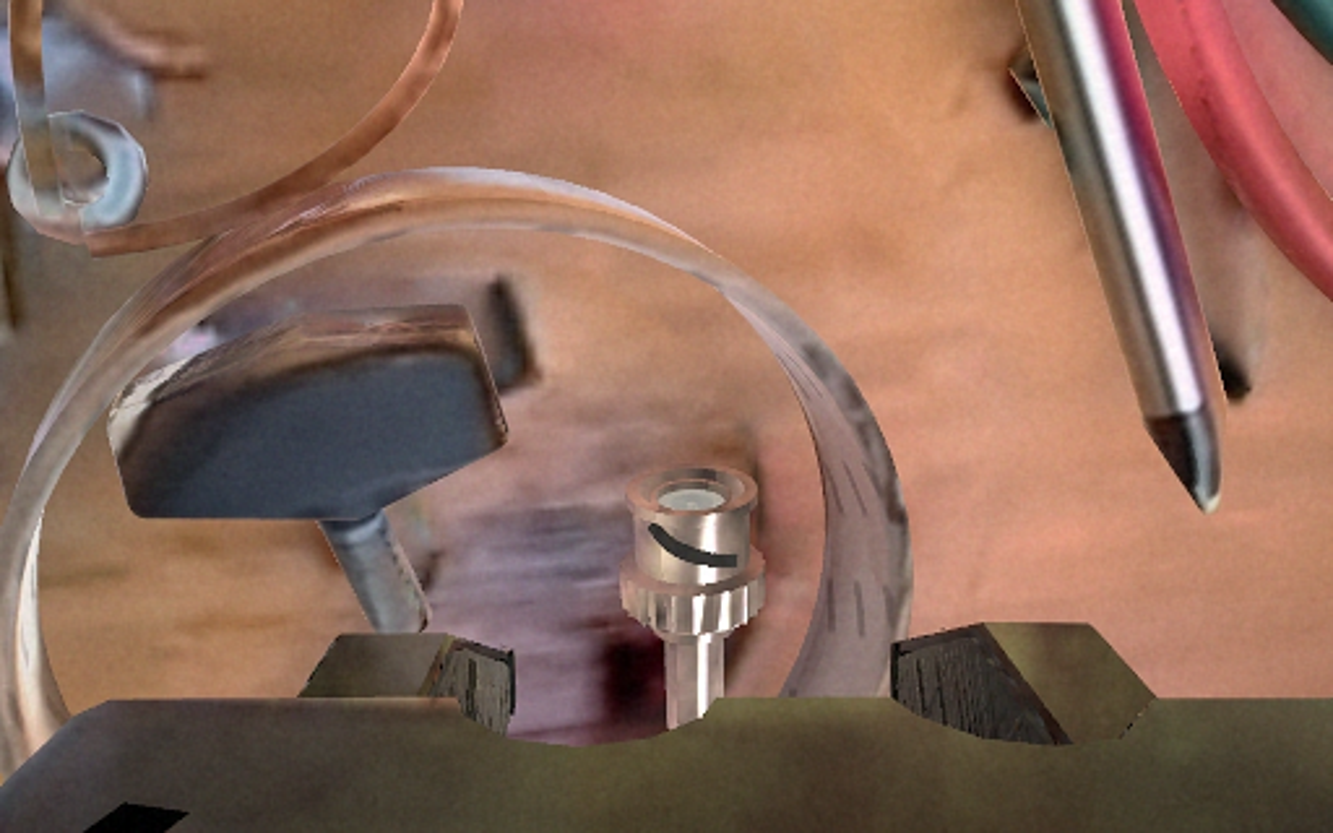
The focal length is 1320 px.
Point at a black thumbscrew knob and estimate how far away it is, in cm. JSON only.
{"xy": [331, 428], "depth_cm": 11.5}
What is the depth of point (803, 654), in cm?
14.6
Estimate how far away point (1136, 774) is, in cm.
2.6
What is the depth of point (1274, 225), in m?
0.14
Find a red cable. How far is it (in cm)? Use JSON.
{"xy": [1271, 186], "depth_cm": 13.6}
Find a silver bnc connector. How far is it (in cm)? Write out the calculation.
Position in the image: (693, 529)
Edges: (622, 596), (764, 596)
Span in pixels = 764 − 622 = 142 px
Actual span ≈ 1.4 cm
Distance from the camera = focal length × actual span / span in pixels = 1320 × 1.4 / 142 = 13.0 cm
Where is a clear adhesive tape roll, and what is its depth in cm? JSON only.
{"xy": [863, 490], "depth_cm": 12.8}
